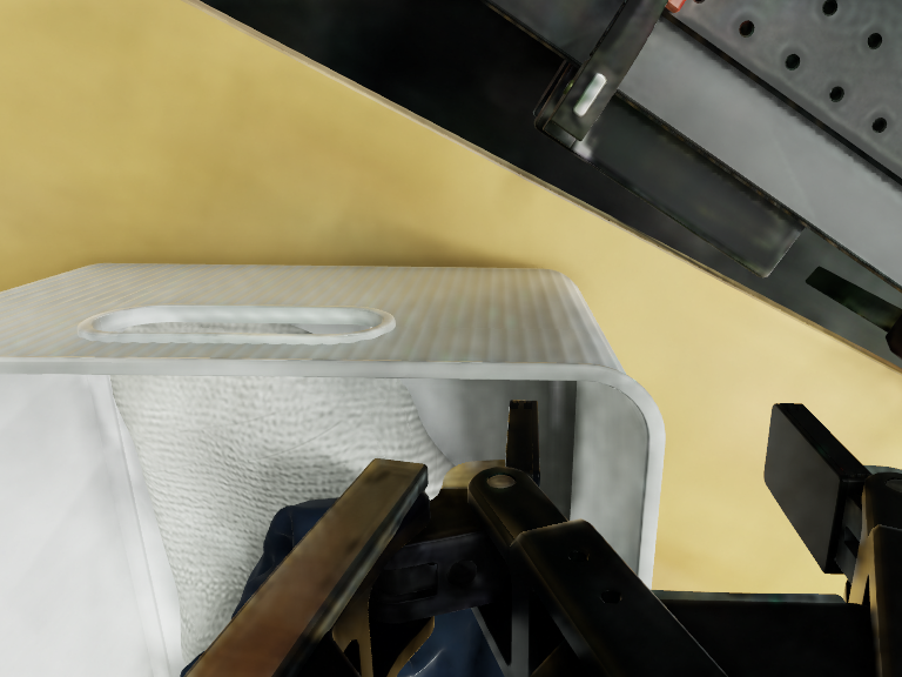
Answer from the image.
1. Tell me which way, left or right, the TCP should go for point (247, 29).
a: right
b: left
b
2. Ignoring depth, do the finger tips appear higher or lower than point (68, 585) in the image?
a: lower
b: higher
b
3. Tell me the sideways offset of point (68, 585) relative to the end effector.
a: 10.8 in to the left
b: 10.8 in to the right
a
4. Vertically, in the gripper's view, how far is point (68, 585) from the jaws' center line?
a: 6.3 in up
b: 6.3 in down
b
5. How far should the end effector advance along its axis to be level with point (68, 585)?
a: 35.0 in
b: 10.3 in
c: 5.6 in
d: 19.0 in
c
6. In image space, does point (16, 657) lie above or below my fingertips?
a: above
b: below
b
